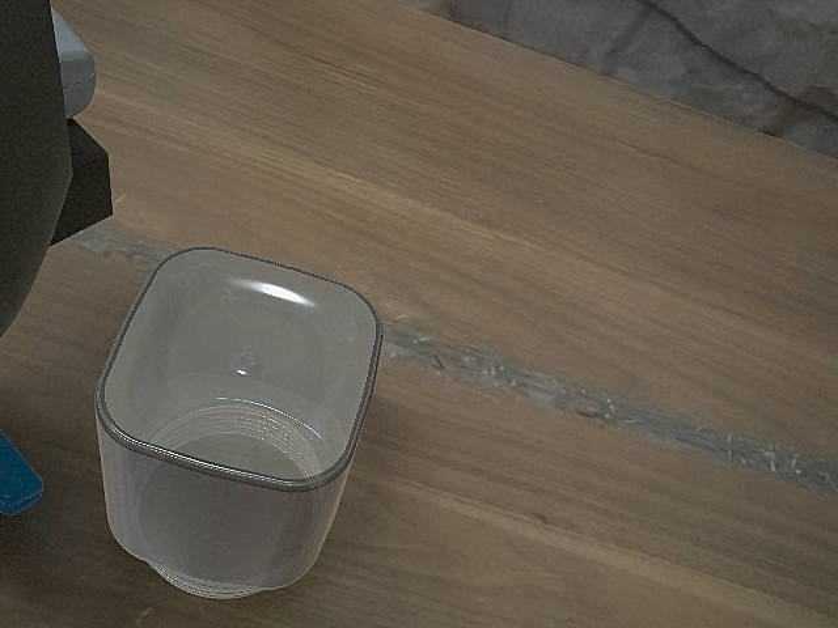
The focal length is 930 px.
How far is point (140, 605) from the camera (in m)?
0.38
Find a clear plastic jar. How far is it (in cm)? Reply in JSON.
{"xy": [223, 476], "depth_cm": 28.4}
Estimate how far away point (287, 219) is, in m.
0.51
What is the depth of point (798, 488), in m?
0.48
